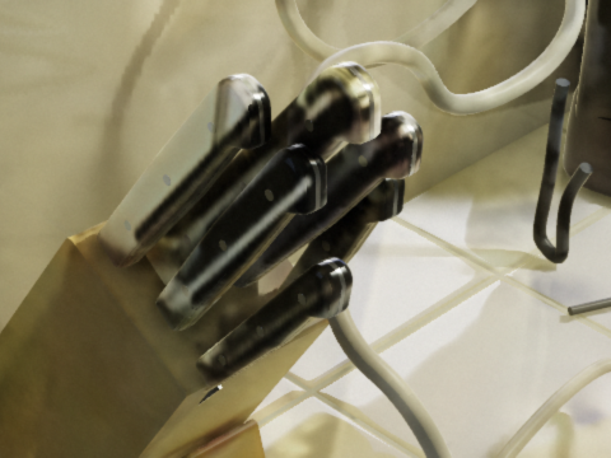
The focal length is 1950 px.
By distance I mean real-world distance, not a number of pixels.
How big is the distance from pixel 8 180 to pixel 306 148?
0.28 m

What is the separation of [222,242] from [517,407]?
331mm

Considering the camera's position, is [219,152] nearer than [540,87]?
Yes

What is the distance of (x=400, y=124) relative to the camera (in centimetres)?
70.1

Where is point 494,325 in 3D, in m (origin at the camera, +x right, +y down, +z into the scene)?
(0.104, 0.053, 1.073)

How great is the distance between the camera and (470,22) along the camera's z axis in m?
1.14

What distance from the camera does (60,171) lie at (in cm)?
94.6

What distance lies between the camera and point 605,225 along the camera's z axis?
1157mm

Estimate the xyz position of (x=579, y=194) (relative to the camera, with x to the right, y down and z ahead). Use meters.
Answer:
(0.166, -0.021, 1.185)

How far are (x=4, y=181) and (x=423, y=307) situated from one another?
0.27 meters

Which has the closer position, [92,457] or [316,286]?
[316,286]

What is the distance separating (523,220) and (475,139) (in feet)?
0.23

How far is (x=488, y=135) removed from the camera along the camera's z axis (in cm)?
121.0

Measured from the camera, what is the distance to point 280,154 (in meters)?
0.69

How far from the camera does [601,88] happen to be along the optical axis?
3.798 feet

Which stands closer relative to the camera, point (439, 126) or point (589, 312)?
point (589, 312)

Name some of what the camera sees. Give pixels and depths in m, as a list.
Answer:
- kitchen knife [224,242]: 0.726 m

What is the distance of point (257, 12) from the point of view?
39.47 inches
